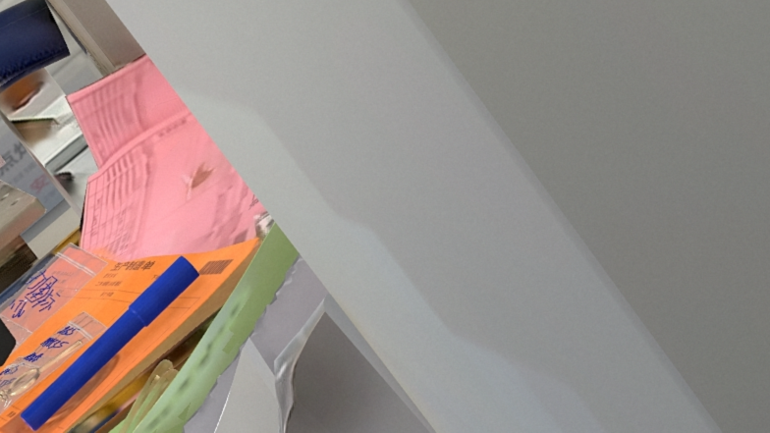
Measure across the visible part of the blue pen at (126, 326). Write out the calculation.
Physical size ≈ 11.0 cm
Edges: (26, 424), (191, 264)
Apparent size = √((191 − 26)² + (424 − 264)²) = 230 px
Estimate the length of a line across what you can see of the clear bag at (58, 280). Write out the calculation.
Physical size ≈ 5.7 cm
Edges: (12, 324), (89, 252)
Apparent size = √((89 − 12)² + (324 − 252)²) = 105 px
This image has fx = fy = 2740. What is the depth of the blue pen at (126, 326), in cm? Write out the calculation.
Distance = focal length × physical size / apparent size = 2740 × 11.0 / 230 = 131.0 cm
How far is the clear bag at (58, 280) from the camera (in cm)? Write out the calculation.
Distance = focal length × physical size / apparent size = 2740 × 5.7 / 105 = 148.7 cm
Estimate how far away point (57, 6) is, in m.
1.591
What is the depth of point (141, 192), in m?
1.524
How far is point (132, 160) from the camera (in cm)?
155.1
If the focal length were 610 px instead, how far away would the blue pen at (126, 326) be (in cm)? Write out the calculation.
Distance = focal length × physical size / apparent size = 610 × 11.0 / 230 = 29.2 cm
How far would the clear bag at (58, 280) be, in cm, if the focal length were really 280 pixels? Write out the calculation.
Distance = focal length × physical size / apparent size = 280 × 5.7 / 105 = 15.2 cm
